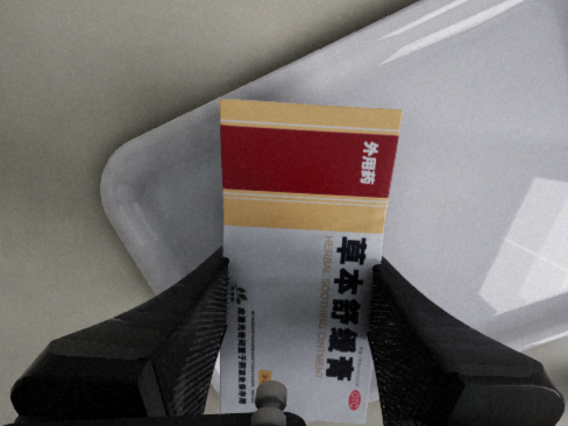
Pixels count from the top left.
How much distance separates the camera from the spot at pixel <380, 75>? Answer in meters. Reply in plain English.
The distance between the lens and the spot at pixel <380, 75> is 0.144 meters.

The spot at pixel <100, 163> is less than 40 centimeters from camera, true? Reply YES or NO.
YES

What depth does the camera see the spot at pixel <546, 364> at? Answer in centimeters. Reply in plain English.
The spot at pixel <546, 364> has a depth from the camera of 18.0 centimeters.

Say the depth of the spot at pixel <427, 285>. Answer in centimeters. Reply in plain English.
Looking through the camera, the spot at pixel <427, 285> is about 16.9 centimeters away.

